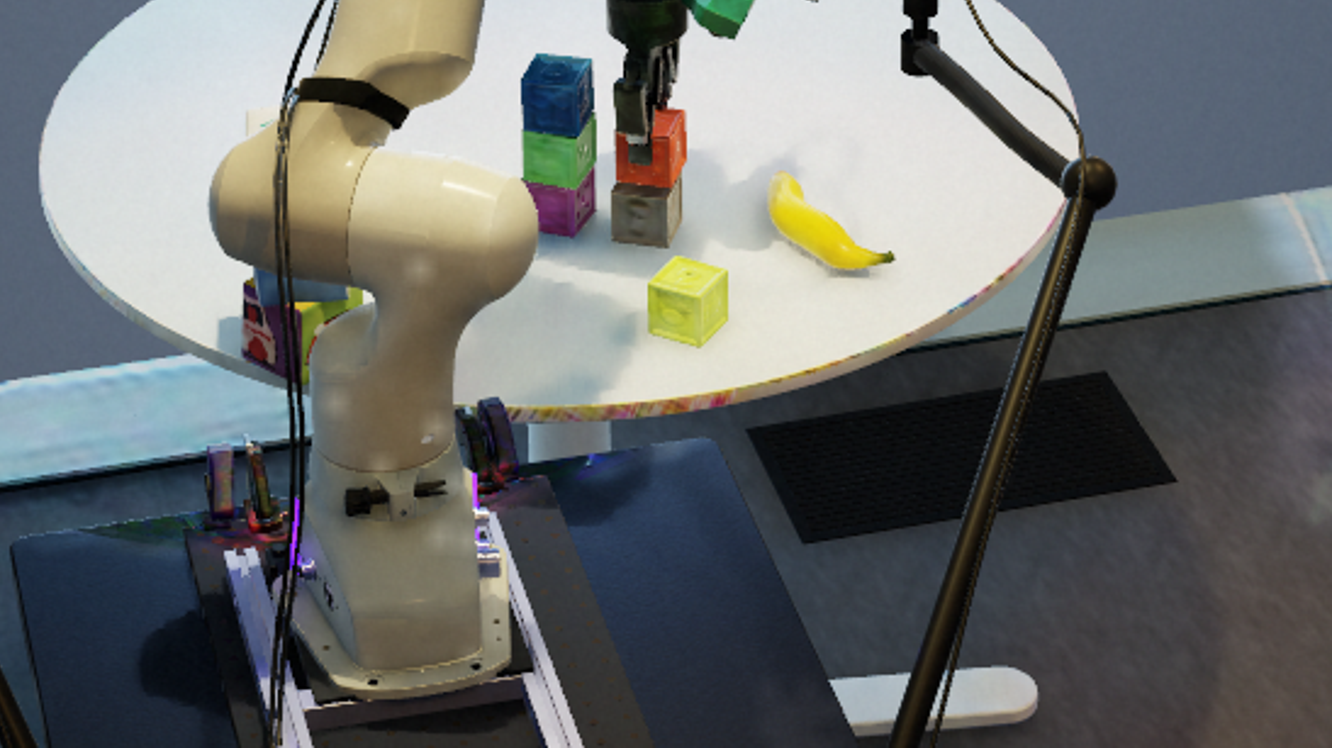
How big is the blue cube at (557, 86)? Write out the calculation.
Real span: about 7.2 cm
Opposite edges: (557, 56), (557, 133)
Span in pixels = 133 - 56 = 77 px
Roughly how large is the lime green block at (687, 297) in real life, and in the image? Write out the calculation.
Real span: about 7.7 cm
Opposite edges: (687, 258), (687, 342)
Span in pixels = 342 - 258 = 84 px
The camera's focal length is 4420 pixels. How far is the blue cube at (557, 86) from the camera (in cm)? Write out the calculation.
Distance = focal length * real span / span in pixels = 4420 * 7.2 / 77 = 413.3 cm
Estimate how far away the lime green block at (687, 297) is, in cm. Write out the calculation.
Distance = focal length * real span / span in pixels = 4420 * 7.7 / 84 = 405.2 cm
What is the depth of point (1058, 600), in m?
4.826
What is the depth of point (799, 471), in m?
5.049
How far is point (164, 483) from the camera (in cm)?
504.9
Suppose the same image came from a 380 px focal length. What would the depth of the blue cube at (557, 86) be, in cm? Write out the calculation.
Distance = focal length * real span / span in pixels = 380 * 7.2 / 77 = 35.5 cm
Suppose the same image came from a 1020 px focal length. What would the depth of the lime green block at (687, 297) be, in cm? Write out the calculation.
Distance = focal length * real span / span in pixels = 1020 * 7.7 / 84 = 93.5 cm
